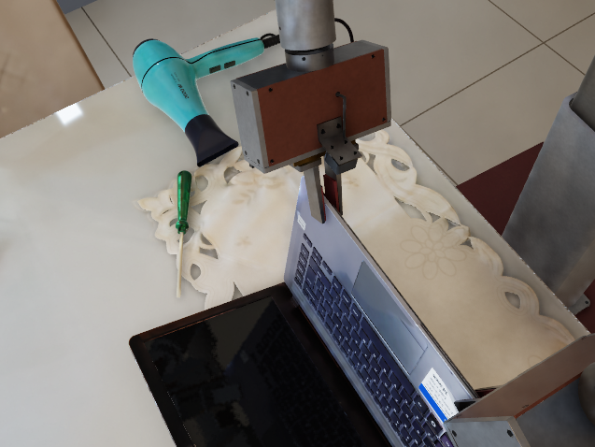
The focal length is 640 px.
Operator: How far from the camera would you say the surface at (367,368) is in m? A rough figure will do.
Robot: 0.73
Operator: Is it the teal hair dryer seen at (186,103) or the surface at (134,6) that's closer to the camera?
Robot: teal hair dryer seen at (186,103)
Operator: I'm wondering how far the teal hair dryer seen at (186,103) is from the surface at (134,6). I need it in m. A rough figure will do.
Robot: 1.56
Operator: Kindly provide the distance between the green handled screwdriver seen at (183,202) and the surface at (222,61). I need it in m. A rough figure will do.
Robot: 0.27
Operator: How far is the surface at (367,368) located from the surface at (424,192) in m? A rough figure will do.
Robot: 0.33
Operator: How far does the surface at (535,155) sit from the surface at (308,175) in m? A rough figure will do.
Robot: 1.03
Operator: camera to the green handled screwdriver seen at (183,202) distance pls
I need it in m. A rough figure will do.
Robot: 0.94
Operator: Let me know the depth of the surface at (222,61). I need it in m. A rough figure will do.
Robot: 1.06
